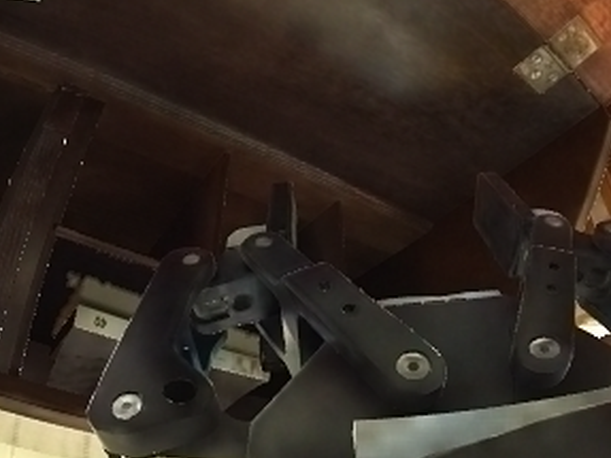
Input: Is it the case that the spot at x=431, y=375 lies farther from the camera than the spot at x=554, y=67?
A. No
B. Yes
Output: A.
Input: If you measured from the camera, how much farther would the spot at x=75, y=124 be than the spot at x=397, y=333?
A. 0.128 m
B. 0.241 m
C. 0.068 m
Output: B.
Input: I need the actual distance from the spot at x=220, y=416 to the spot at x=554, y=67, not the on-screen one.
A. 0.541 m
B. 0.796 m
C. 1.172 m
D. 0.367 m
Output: D.
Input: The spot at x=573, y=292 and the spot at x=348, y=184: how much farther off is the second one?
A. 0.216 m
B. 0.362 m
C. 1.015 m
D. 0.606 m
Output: B.
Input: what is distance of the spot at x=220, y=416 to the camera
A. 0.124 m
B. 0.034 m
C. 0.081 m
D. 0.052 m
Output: C.
